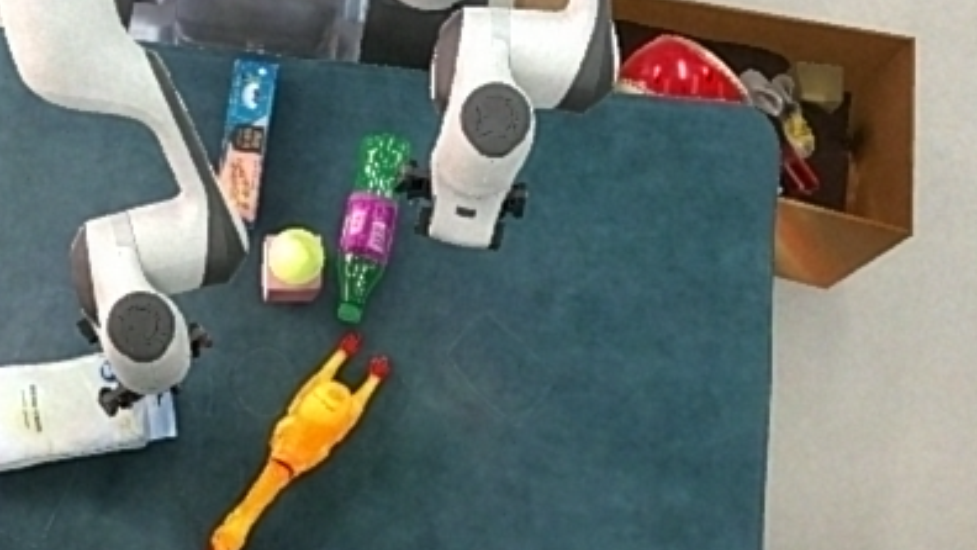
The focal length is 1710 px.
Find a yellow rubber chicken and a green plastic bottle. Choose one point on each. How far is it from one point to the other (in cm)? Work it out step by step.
Yellow rubber chicken: pixel (312, 408), depth ≈ 210.4 cm
Green plastic bottle: pixel (376, 223), depth ≈ 215.3 cm
Difference in the image plane ≈ 24.5 cm
Depth difference = 215.3 − 210.4 = 4.9 cm
Distance = √(difference in the image plane² + depth difference²) = √(24.5² + 4.9²) = 25.0 cm
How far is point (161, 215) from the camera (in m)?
1.755
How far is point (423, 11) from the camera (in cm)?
227.9
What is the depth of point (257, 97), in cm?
219.6
